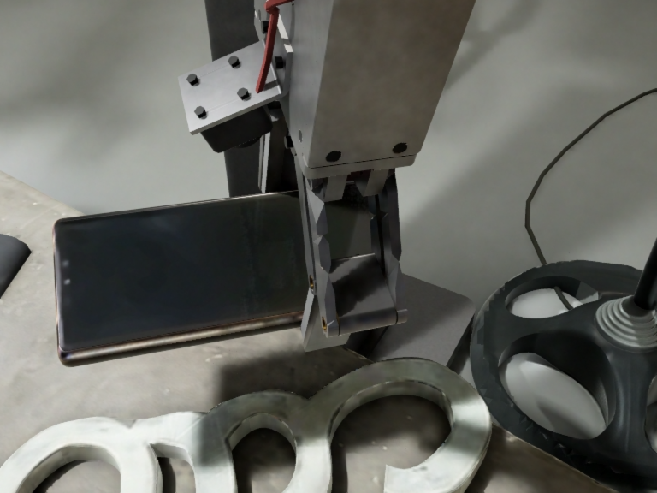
Could you work out the distance between the black phone seen at (x=168, y=305) and the point at (x=134, y=406)?
A: 11.6 centimeters B: 20.6 centimeters
A
What's the camera's distance to the point at (x=93, y=98)?
A: 365.3 centimeters B: 178.4 centimeters C: 747.7 centimeters
B
I need the actual distance from the point at (x=509, y=394) to the point at (x=93, y=98), not the on-screen one.
A: 133.9 centimeters B: 278.1 centimeters
A
Hey, which is nearer the camera, the point at (x=134, y=406) or the black phone seen at (x=168, y=305)?
A: the black phone seen at (x=168, y=305) B: the point at (x=134, y=406)
A
Checking: how far is the point at (x=352, y=341) from my camera right now?
A: 99.7 centimeters B: 61.3 centimeters C: 162.3 centimeters D: 37.6 centimeters
A
